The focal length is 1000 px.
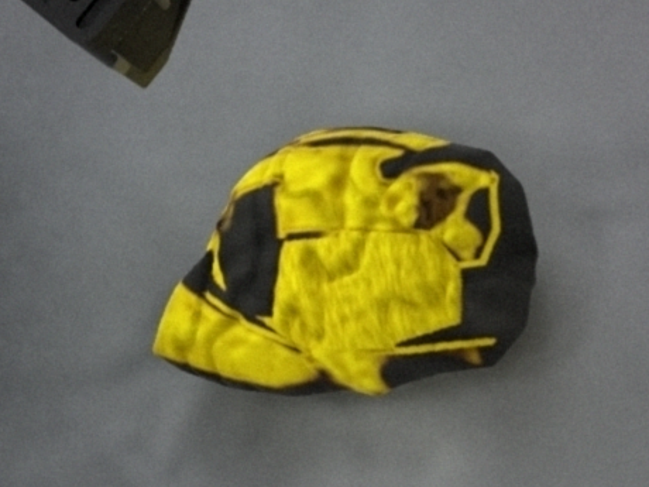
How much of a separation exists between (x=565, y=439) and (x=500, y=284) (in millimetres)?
88

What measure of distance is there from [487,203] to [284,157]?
10.0 cm

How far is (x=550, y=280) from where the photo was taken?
1.774 ft

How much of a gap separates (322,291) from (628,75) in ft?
0.988

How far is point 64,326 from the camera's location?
1.708 feet

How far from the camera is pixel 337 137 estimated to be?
48.4 centimetres

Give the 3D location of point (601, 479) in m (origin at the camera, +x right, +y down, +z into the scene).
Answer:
(0.134, 0.114, 0.477)

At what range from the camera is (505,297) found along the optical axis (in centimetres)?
47.1

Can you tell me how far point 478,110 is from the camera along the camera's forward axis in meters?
0.609

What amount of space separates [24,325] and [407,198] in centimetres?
21.2

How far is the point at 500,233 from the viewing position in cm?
47.4

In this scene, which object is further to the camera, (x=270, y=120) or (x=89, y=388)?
(x=270, y=120)

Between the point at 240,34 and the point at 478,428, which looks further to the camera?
the point at 240,34

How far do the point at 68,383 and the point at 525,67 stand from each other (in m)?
0.339

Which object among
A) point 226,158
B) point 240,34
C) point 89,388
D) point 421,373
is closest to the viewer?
point 421,373

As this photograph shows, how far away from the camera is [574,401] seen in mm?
500

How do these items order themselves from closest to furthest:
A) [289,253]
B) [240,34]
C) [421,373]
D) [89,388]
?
[289,253] → [421,373] → [89,388] → [240,34]

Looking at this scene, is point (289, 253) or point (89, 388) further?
point (89, 388)

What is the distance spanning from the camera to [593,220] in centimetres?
56.4

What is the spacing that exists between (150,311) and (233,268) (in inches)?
3.89

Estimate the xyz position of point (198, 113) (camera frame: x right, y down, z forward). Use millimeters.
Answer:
(-76, -78, 604)

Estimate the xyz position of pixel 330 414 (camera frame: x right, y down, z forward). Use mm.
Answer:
(3, 85, 495)

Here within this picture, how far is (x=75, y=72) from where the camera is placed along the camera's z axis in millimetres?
621
